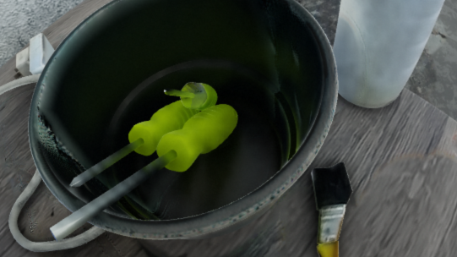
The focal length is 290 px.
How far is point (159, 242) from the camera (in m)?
0.21
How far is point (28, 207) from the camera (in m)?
0.24
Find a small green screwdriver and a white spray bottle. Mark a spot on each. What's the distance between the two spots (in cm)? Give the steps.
Small green screwdriver: at (193, 95), depth ~ 18.0 cm
White spray bottle: at (369, 28), depth ~ 18.1 cm
Offset in the image plane ~ 13.2 cm
Depth offset = 18.1 - 18.0 = 0.1 cm
Straight-line distance = sqrt(offset in the image plane**2 + depth offset**2) = sqrt(13.2**2 + 0.1**2) = 13.2 cm
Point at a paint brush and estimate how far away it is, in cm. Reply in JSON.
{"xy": [331, 178], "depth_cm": 21.1}
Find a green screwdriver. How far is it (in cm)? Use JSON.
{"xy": [176, 145], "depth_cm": 15.9}
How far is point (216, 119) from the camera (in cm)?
19.7
